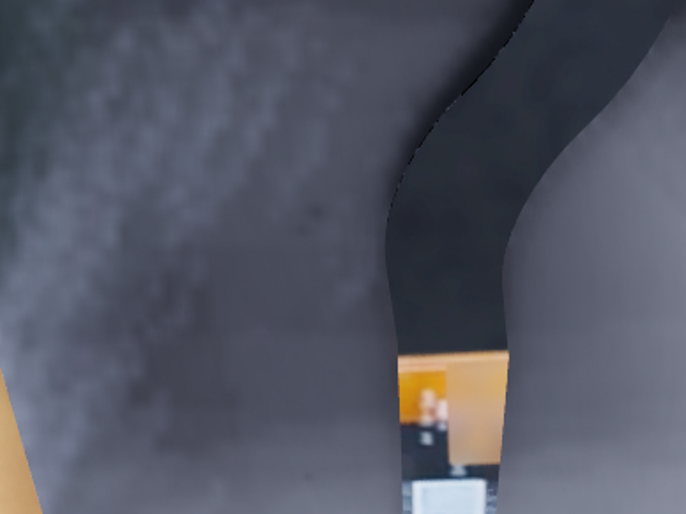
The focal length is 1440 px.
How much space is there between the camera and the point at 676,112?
0.118 meters

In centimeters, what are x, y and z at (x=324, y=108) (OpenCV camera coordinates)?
(-0.2, -1.2, 11.8)

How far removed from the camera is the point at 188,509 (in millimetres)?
153

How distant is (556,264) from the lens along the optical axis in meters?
0.129

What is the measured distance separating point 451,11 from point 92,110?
0.031 metres

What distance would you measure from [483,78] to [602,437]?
4.8 centimetres

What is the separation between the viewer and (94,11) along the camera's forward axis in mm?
113

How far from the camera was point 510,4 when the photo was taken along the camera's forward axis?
111 millimetres

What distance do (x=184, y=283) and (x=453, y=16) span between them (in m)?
0.037

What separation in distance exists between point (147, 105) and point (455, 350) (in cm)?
3.8

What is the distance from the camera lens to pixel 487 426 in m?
0.143

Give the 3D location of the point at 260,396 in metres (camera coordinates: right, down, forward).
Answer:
(-0.008, 0.014, 0.141)

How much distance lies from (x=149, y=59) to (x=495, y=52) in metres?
0.028

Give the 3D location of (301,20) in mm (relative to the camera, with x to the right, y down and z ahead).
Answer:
(-3, -19, 113)

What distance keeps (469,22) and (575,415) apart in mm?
48

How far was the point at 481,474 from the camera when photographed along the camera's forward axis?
0.148 meters

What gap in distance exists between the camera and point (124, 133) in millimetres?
120

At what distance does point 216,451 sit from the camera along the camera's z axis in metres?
0.147
